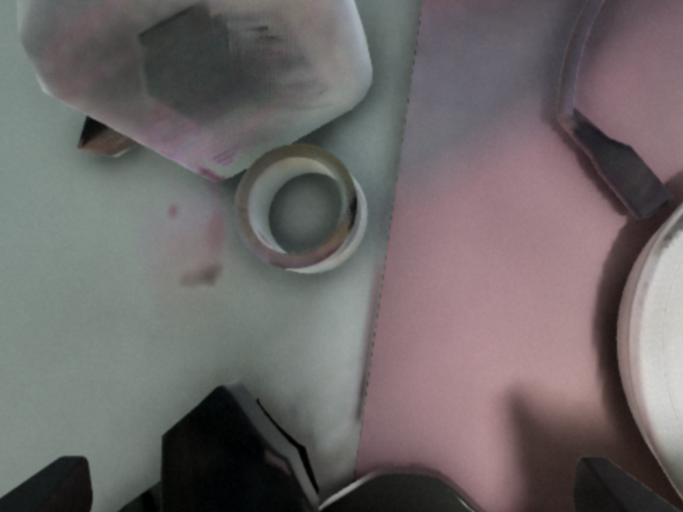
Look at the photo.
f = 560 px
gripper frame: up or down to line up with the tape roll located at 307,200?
up
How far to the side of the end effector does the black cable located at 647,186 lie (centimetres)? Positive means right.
+7.5
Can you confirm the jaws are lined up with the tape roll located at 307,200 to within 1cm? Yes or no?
No.
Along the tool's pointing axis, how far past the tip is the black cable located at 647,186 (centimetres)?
5.0
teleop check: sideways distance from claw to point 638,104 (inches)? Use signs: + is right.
+3.3
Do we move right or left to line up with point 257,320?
left
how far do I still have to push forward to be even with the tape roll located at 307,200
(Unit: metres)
0.082
